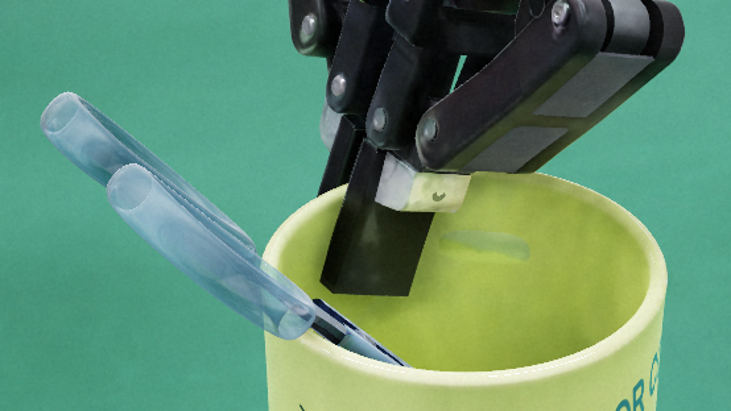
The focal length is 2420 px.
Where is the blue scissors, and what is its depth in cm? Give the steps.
Position in the image: (141, 190)
Edge pixels: (46, 108), (306, 331)
Apparent size = sqrt((306 - 46)^2 + (331 - 108)^2) = 343 px
Physical size ≈ 6.4 cm
Depth = focal length * physical size / apparent size = 2420 * 6.4 / 343 = 45.2 cm
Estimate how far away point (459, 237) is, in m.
0.55
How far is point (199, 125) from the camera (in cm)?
82.6
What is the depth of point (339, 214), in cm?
53.6
